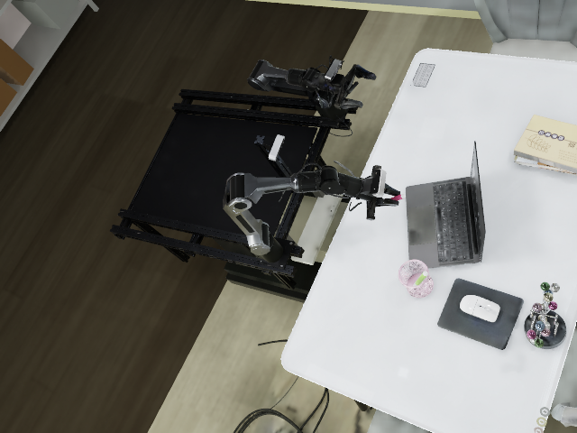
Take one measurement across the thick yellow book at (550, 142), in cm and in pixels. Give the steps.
Physical size ≈ 14.3 cm
Edges: (544, 164), (557, 120)
Apparent size = √((557 - 544)² + (164 - 120)²) = 46 px
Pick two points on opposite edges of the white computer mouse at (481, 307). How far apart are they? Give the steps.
Physical size ≈ 10.4 cm
Edges: (461, 300), (498, 314)
Apparent size = √((498 - 461)² + (314 - 300)²) = 40 px
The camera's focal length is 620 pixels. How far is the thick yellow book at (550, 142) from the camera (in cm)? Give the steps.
Distance from the camera = focal length × physical size / apparent size = 620 × 14.3 / 46 = 192.7 cm
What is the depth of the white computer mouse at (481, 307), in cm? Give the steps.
Distance from the camera = focal length × physical size / apparent size = 620 × 10.4 / 40 = 161.2 cm
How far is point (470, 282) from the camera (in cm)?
180.9
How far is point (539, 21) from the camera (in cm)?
239.5
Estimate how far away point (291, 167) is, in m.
2.301
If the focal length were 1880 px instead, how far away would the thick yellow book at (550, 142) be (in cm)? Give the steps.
Distance from the camera = focal length × physical size / apparent size = 1880 × 14.3 / 46 = 584.4 cm
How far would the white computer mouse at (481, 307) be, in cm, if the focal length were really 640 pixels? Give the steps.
Distance from the camera = focal length × physical size / apparent size = 640 × 10.4 / 40 = 166.4 cm
